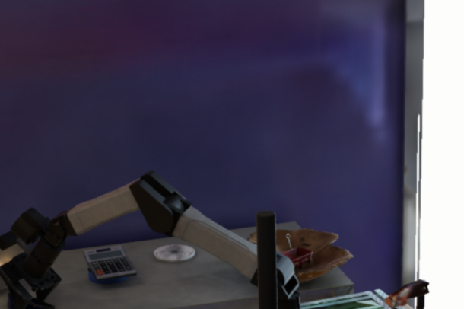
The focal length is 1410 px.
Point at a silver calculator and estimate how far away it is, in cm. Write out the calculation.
Pixel: (109, 259)
Endpoints: (88, 266), (129, 260)
Size in pixels = √((129 - 88)² + (266 - 260)²) = 41 px
Real size ≈ 10.3 cm
Depth = focal length · real size / size in pixels = 1410 · 10.3 / 41 = 354.2 cm
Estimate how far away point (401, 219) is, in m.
3.825
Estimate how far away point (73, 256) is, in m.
3.593
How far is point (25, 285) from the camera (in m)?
3.442
